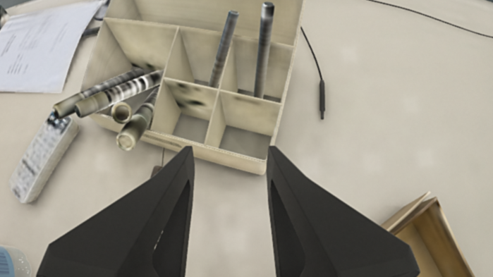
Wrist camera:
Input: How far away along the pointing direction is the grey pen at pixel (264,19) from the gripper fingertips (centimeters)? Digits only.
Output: 13
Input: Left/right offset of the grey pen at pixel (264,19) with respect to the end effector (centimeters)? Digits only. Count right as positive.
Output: 3
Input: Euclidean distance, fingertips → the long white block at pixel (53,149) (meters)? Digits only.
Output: 0.28
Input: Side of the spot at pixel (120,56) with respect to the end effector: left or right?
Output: left
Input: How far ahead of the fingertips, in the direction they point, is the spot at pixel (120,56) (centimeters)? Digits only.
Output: 23
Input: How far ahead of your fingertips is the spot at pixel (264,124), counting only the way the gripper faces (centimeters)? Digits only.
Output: 14
